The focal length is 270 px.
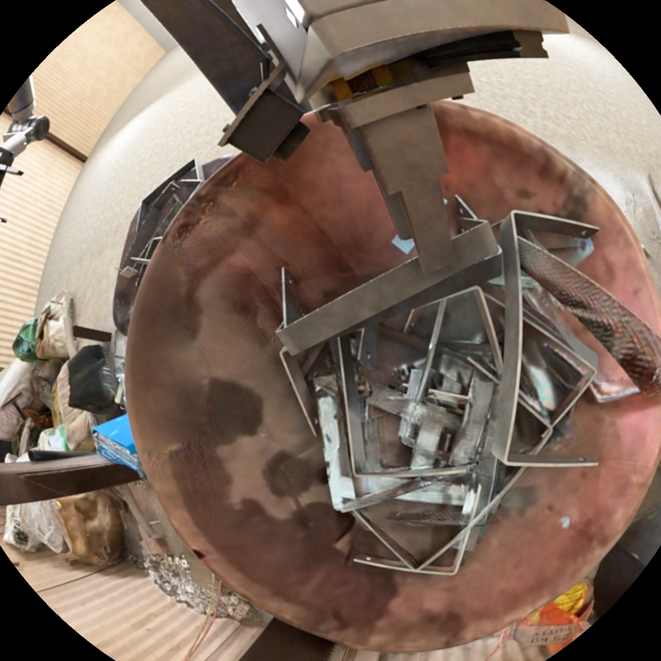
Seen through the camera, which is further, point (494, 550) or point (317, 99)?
point (494, 550)

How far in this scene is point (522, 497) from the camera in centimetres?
14.6

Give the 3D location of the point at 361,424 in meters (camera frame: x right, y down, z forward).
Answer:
(0.027, 0.080, 0.221)

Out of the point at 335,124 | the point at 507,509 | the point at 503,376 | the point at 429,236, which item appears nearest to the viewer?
the point at 335,124

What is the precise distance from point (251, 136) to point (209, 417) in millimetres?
200

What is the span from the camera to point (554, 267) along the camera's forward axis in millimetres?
87

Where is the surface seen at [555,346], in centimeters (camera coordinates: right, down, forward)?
(18.3, 1.3, 16.7)

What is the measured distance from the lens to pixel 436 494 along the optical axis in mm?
180

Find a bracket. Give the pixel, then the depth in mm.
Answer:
(384, 287), 142 mm

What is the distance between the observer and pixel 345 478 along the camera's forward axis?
7.27 inches

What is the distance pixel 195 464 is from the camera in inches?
6.88

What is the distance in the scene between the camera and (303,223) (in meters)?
0.215

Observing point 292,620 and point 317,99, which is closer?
point 317,99

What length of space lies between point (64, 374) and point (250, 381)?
142.7 cm

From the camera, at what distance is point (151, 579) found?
0.650 m

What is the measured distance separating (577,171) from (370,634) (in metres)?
0.347

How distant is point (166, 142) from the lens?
1.188 metres

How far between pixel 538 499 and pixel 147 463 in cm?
29.5
